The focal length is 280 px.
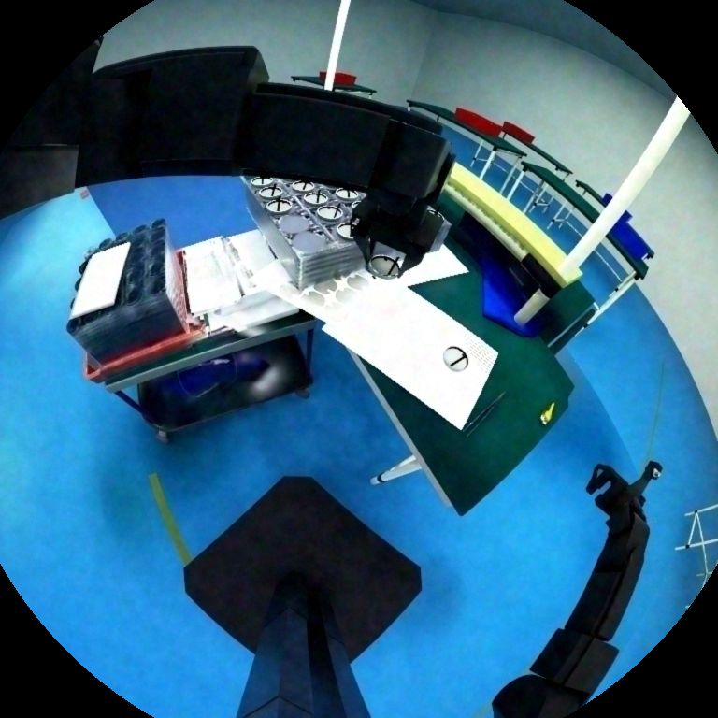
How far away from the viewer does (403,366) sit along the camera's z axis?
0.44 m

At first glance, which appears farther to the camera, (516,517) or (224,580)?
(516,517)

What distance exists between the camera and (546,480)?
121.7 centimetres

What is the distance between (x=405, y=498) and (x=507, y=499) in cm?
53.9

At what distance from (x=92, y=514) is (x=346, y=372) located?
4.659ft

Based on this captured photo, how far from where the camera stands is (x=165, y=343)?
623 millimetres

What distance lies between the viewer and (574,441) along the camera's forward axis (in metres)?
1.37

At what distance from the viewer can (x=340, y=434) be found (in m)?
1.17

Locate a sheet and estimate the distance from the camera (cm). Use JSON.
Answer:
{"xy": [374, 322], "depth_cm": 47.1}

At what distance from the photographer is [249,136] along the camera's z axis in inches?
5.86

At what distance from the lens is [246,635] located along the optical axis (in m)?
0.53

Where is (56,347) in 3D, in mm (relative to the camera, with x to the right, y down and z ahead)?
(-1824, -70, 1017)

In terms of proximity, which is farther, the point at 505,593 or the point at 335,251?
the point at 505,593

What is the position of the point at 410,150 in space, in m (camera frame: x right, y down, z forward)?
(0.039, -0.157, 0.172)

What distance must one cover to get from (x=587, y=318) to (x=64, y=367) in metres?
2.40

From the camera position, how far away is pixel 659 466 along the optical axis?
271 millimetres

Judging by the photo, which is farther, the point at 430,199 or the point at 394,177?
the point at 430,199

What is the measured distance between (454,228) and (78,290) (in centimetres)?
103.0
